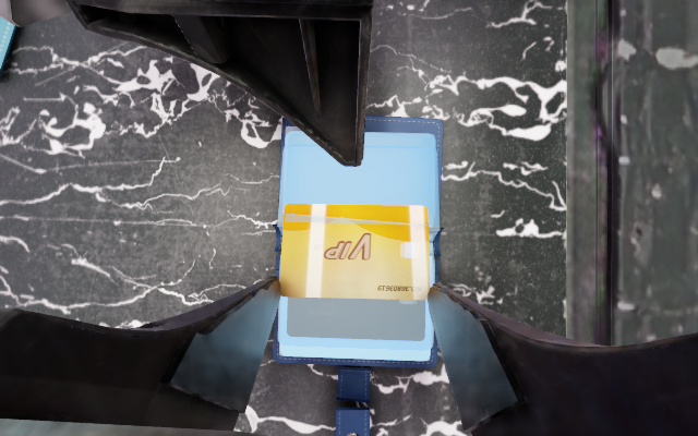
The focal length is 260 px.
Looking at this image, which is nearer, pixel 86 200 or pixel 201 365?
pixel 201 365

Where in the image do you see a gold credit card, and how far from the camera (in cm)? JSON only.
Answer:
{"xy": [323, 257], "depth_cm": 15.0}

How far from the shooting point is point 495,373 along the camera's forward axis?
0.265 feet

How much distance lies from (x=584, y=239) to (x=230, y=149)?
247 mm

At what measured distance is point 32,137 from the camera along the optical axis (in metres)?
0.177

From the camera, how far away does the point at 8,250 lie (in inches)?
6.92

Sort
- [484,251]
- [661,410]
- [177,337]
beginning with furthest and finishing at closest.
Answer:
[484,251], [177,337], [661,410]

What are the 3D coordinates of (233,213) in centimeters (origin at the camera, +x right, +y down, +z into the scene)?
(-7.7, -0.3, 17.4)

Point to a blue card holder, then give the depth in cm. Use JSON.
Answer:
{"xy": [399, 177], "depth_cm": 15.8}

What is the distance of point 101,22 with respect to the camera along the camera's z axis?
0.300 ft

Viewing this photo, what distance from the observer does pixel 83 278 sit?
0.175 meters

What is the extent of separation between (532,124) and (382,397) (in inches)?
8.03

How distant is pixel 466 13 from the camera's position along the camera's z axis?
0.173 meters

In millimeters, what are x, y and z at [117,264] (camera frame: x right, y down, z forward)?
(-155, 31, 174)

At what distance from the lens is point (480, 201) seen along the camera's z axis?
0.171 metres

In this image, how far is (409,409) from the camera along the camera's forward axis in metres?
0.169

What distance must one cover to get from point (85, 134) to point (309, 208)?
0.540 feet

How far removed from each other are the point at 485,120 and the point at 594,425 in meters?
0.165
